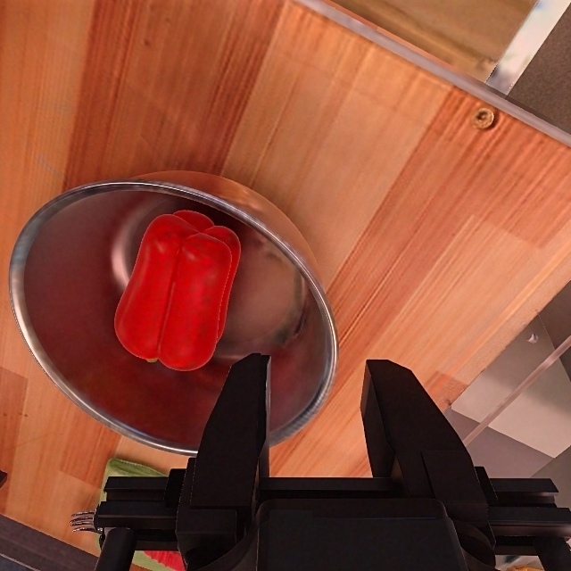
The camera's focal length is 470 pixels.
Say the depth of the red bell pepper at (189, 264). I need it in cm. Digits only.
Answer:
16.1
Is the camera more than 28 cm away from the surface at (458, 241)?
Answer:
Nope.
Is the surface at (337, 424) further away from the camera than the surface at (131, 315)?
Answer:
Yep.
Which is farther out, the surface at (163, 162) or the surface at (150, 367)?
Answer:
surface at (150, 367)
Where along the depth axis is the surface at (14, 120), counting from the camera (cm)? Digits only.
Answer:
18.5
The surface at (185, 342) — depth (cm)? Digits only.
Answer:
17.1
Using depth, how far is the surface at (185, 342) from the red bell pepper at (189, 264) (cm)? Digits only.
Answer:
3.0
